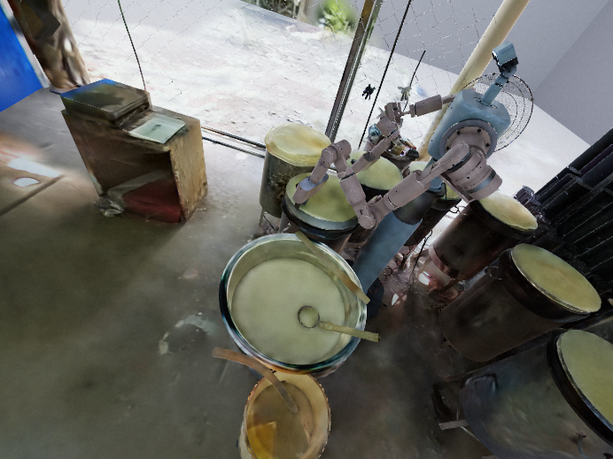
<question>What's the depth to the point at 97,327?</question>
<answer>about 4.4 ft</answer>
<question>what depth is the large dark cylinder seen at 458,259 at</question>
<answer>about 5.7 ft</answer>
<question>Pick the farther one: the point at 446,403 or the point at 500,110.</question>
<answer>the point at 446,403</answer>
<question>Find the distance between the point at 178,261 and the camera.</question>
<answer>about 5.6 ft</answer>
